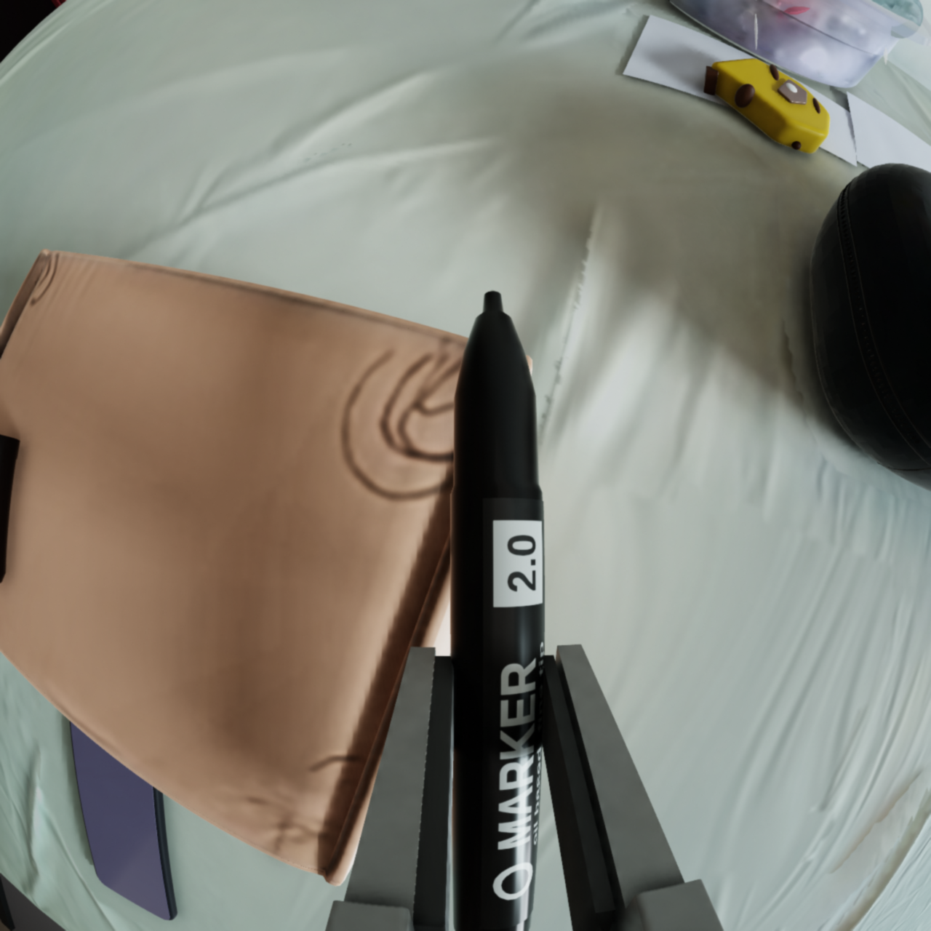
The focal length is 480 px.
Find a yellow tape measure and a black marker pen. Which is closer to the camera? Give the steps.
Yellow tape measure: pixel (746, 89), depth ~ 21.9 cm
Black marker pen: pixel (505, 487), depth ~ 7.0 cm
Depths: 7.0 < 21.9
Closer to the camera: black marker pen
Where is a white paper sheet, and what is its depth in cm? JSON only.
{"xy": [675, 45], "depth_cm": 25.8}
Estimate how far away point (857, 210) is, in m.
0.152
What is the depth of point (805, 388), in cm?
21.3
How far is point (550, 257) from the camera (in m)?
0.226
